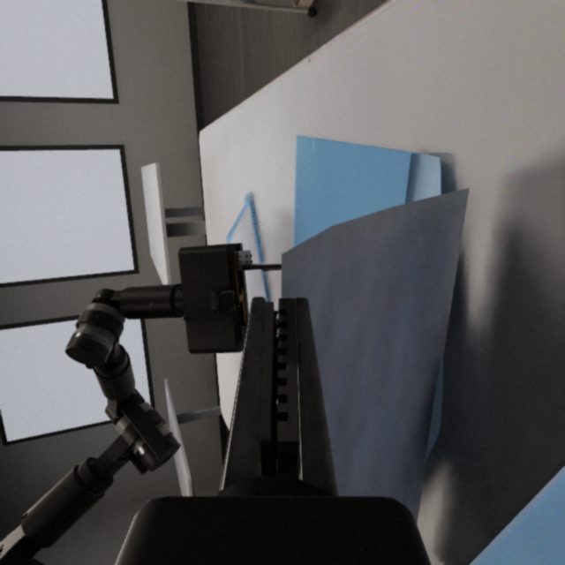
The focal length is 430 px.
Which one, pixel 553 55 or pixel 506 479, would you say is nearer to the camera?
pixel 553 55

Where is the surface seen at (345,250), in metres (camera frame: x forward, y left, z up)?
(0.172, -0.025, 0.013)

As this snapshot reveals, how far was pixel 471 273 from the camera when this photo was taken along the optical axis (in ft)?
0.914

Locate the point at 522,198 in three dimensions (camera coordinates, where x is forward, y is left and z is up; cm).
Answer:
(23.7, -13.3, 4.7)

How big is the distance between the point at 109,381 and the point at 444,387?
1.893ft

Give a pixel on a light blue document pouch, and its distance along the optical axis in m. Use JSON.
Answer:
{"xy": [247, 199], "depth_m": 0.717}

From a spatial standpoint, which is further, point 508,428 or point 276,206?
point 276,206

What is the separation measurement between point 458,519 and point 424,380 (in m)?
0.128

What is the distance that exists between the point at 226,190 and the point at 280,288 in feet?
1.106

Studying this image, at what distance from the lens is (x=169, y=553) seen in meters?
0.031

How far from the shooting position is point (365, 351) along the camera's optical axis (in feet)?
0.687

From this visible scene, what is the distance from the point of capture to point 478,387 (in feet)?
0.936

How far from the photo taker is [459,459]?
1.020 ft

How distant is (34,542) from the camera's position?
2.603 feet

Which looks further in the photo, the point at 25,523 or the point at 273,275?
the point at 25,523

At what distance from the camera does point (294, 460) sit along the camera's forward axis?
79 mm

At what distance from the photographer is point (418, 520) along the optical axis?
1.209ft

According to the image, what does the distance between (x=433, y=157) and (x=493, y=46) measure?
0.071 meters
